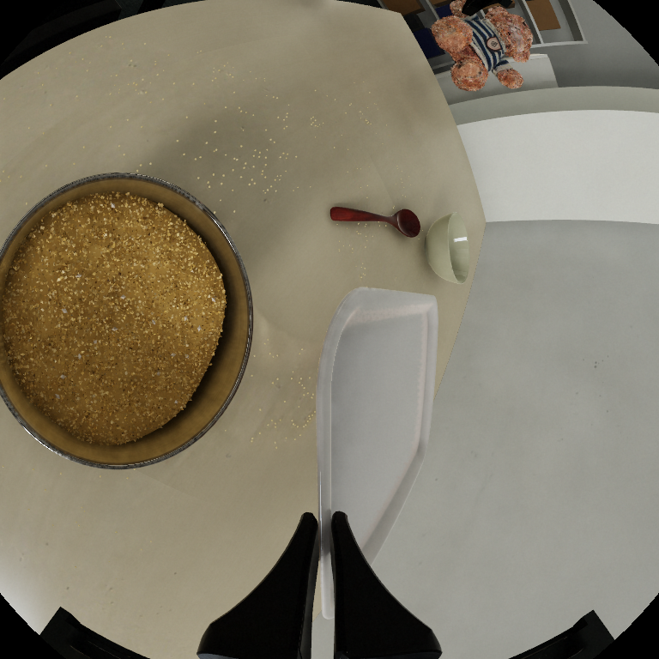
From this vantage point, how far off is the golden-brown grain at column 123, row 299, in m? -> 0.121
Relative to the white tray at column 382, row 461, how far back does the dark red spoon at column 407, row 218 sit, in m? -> 0.208
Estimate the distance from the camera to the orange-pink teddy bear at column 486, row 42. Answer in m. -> 0.287
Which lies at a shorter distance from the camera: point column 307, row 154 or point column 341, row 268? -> point column 307, row 154
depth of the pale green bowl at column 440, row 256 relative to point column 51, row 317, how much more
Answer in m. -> 0.323
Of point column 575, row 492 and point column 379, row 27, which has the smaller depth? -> point column 575, row 492
